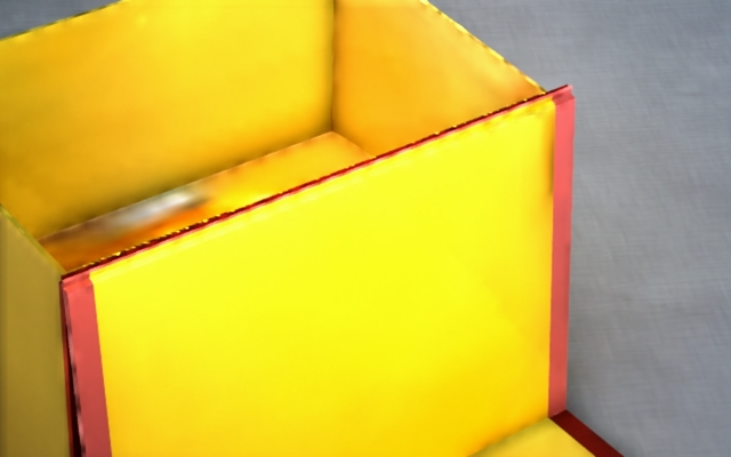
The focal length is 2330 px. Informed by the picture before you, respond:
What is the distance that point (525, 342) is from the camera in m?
0.584

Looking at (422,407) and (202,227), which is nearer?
(202,227)

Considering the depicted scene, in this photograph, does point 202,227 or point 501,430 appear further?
point 501,430

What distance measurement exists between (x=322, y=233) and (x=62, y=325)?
0.064 m

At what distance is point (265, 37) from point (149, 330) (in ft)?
0.445

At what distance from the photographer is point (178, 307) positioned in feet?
1.674

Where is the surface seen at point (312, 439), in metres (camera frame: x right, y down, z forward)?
(-0.013, 0.050, 0.553)

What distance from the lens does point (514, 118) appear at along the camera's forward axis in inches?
21.54

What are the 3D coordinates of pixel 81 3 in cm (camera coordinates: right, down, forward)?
(-9.4, -7.5, 77.7)

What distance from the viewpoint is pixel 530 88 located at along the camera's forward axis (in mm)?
562

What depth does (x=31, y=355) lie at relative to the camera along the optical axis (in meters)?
0.526

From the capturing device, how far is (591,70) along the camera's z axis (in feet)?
2.462

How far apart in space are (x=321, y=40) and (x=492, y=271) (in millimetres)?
101

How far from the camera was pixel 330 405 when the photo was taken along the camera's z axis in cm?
55.2

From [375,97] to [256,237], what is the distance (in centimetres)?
12.1

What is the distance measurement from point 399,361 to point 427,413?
2.1 centimetres

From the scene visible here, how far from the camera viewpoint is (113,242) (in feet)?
1.979

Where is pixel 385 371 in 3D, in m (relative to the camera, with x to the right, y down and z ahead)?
(0.005, 0.034, 0.558)

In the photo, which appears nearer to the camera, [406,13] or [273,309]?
[273,309]

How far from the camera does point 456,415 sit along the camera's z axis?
22.85 inches

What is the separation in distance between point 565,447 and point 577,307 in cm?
6.6

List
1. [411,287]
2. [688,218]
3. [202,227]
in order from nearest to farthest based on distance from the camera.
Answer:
[202,227]
[411,287]
[688,218]

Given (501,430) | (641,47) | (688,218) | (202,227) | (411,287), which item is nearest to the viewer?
(202,227)
